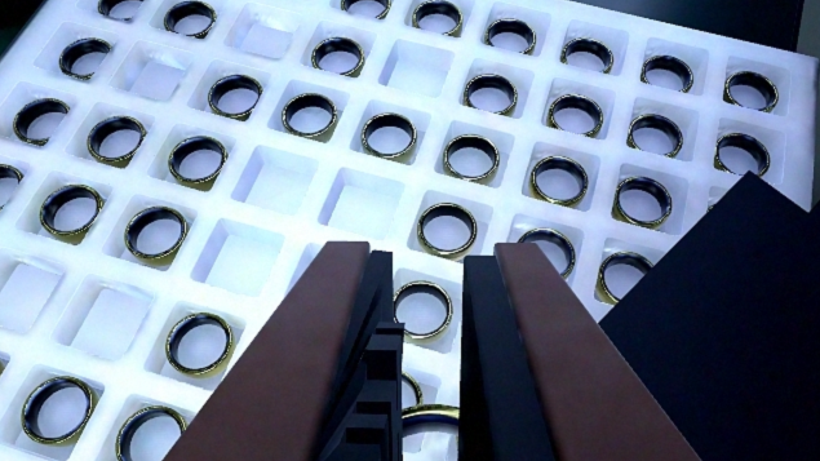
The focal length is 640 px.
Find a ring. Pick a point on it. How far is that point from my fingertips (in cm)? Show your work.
Where the fingertips would meet: pixel (430, 367), depth ≈ 6.6 cm
Ring: pixel (406, 125), depth ≈ 27.0 cm
Forward = object depth − fingertip depth = 27.0 − 6.6 = 20.4 cm
Right of the fingertips ≈ -1.1 cm
Down from the fingertips ≈ -7.6 cm
Distance = √(forward² + right² + down²) = √(20.4² + (-1.1)² + (-7.6)²) = 21.8 cm
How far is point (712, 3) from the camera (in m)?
0.321
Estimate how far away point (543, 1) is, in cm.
29.3
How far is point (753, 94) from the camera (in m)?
0.289
